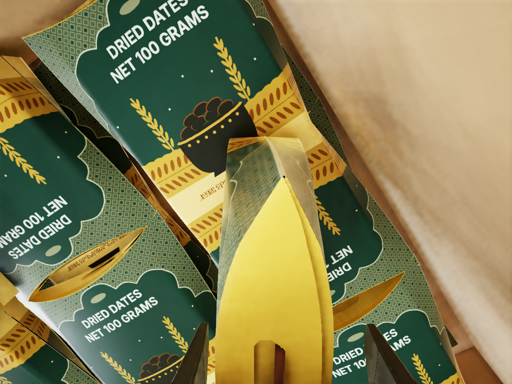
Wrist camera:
The lateral shift required before the jaws line up with the spot at (249,45) is 0.016 m to the left.
Horizontally, the spot at (89,278) is offset from the gripper to the left.
The side of the gripper that the spot at (89,23) is on is the left.
For the arm to point straight at the spot at (89,23), its up/down shift in the gripper's own frame is 0.135 m up.
